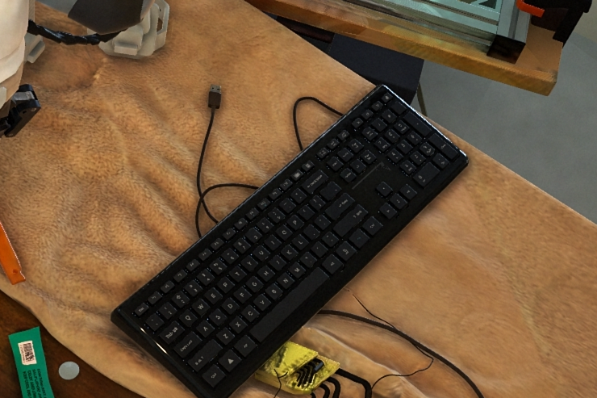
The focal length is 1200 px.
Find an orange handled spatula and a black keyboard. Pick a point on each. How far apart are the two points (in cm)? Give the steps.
Orange handled spatula: at (2, 253), depth ≈ 121.0 cm
Black keyboard: at (278, 248), depth ≈ 124.2 cm
Offset across the image ≈ 28.2 cm
Depth offset = 124.2 − 121.0 = 3.2 cm
Total distance = √(offset across the image² + depth offset²) = √(28.2² + 3.2²) = 28.4 cm
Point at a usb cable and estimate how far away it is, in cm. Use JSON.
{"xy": [215, 96], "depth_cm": 135.7}
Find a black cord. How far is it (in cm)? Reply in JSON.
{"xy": [473, 387], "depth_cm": 119.8}
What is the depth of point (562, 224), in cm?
133.9
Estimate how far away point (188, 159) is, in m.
1.313
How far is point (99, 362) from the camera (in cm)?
117.2
